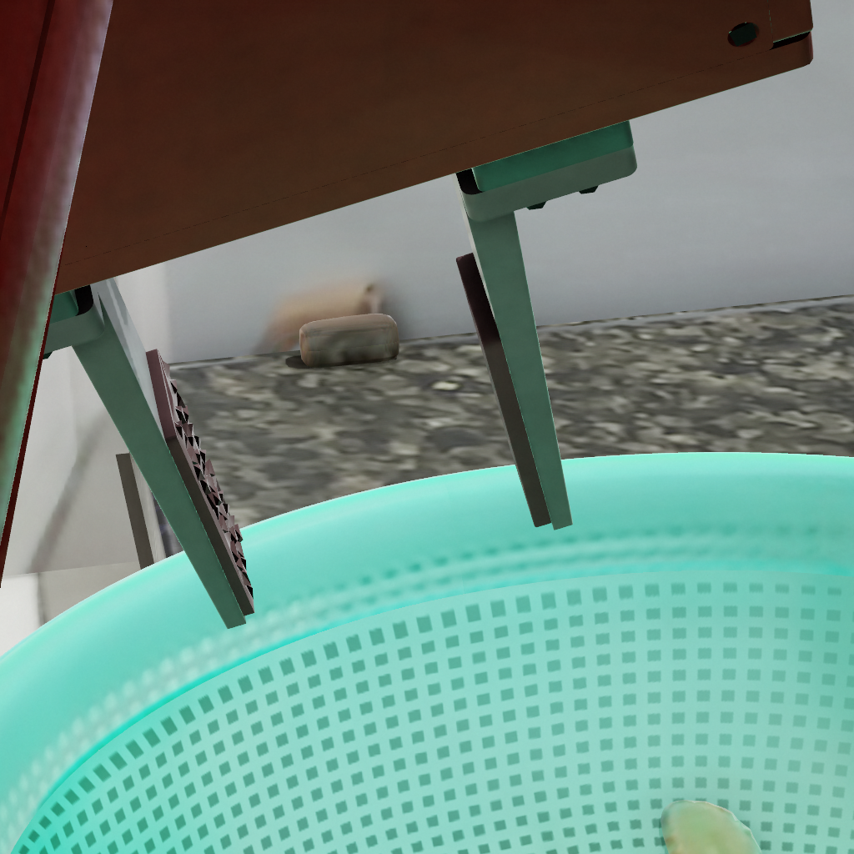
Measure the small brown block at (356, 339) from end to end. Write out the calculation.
Real size: about 3.6 cm
Endpoints: (299, 345), (398, 335)
Apparent size = sqrt((398 - 299)^2 + (345 - 335)^2) = 100 px
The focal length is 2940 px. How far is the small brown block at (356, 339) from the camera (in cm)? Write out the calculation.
Distance from the camera = focal length * real size / apparent size = 2940 * 3.6 / 100 = 105.8 cm
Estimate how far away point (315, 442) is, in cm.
98.4
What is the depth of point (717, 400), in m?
1.004
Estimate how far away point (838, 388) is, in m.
1.011
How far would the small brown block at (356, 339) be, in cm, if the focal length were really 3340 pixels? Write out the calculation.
Distance from the camera = focal length * real size / apparent size = 3340 * 3.6 / 100 = 120.2 cm
